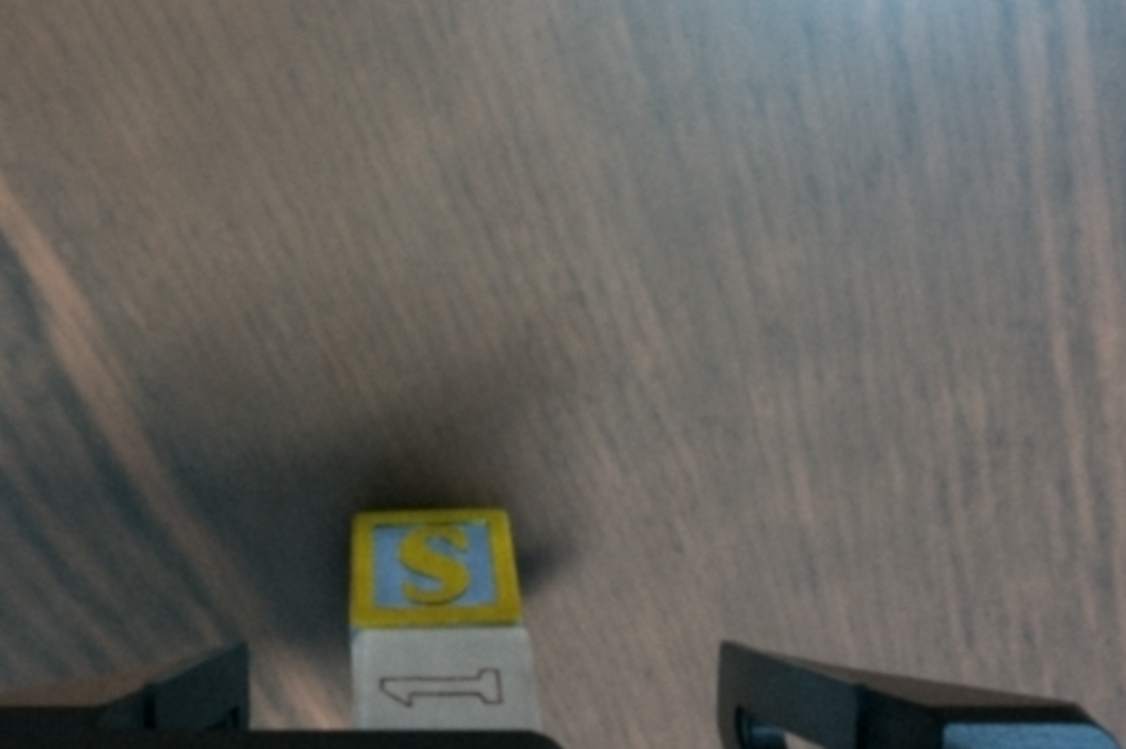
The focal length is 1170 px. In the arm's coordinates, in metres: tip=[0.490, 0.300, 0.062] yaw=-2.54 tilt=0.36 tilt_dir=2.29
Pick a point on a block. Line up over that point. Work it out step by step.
Block: at (396, 594)
Where the gripper would land: (480, 655)
Gap right in the image ≈ -0.015 m
Gap up in the image ≈ 0.005 m
Image right, in the arm's axes = (cos(yaw), sin(yaw)) = (cos(-2.54), sin(-2.54)) = (-0.824, -0.566)
Image up, in the arm's axes = (-sin(yaw), cos(yaw)) = (0.566, -0.824)
Move = gap right * image right + gap up * image up = -0.015 * (-0.824, -0.566) + 0.005 * (0.566, -0.824) = (0.015, 0.004) m
Target = tip + move = (0.490, 0.300) + (0.015, 0.004) = (0.505, 0.304) m
Length of the move = sqrt(0.015^2 + 0.004^2) = 0.016 m
Already lined up (within 0.02 m)? 0.016 < 0.02, so yes
